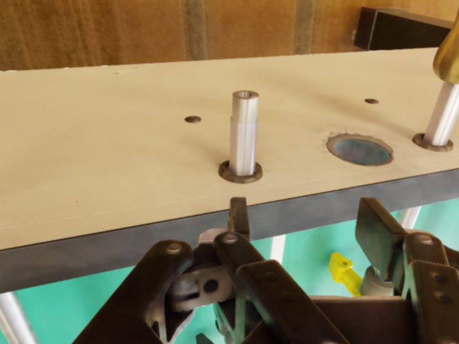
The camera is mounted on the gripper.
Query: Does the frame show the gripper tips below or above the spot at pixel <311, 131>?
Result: Below
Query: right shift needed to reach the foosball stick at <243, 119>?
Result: No
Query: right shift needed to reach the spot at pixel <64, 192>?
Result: No
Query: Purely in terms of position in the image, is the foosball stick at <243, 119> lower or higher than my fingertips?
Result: Higher
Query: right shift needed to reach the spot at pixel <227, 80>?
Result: No
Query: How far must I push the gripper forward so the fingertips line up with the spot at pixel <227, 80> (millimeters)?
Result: 235 millimeters
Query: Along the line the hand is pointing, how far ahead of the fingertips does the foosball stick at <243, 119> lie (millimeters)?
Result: 41 millimeters
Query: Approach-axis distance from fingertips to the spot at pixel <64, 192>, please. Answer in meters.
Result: 0.030 meters
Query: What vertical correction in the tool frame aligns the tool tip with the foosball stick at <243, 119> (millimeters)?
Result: 36 millimeters up
